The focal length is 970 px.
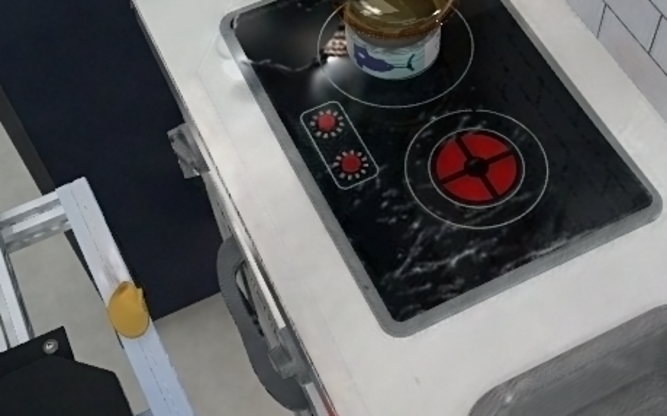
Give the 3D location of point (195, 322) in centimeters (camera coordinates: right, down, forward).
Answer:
(-18.7, 15.5, 132.7)

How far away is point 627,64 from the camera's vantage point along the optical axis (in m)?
0.646

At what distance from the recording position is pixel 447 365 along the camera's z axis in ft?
1.812

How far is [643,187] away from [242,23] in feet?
0.973

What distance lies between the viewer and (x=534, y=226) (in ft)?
1.938

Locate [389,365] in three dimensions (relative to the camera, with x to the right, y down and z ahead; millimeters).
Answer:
(32, 90, 555)

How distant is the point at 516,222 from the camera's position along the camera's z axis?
593mm

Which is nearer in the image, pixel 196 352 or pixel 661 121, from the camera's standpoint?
pixel 661 121

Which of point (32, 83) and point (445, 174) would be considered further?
point (32, 83)

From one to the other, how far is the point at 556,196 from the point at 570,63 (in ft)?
0.367

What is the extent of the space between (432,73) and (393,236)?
0.130 metres

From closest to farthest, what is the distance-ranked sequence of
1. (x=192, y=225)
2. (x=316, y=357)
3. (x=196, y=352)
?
(x=316, y=357)
(x=192, y=225)
(x=196, y=352)

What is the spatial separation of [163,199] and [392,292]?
0.618 meters

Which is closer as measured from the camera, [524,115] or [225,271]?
[524,115]

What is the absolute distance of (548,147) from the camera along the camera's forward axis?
620mm

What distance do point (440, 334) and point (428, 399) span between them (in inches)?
1.57

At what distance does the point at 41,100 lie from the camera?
3.130 ft

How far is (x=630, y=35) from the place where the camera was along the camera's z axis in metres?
0.627

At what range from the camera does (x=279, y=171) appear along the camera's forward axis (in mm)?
628

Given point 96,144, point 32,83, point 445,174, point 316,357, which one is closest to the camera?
point 316,357

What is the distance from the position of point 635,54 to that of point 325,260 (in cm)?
24.5

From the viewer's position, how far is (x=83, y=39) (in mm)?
920

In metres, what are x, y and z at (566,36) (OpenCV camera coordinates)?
(0.162, -0.119, 0.672)
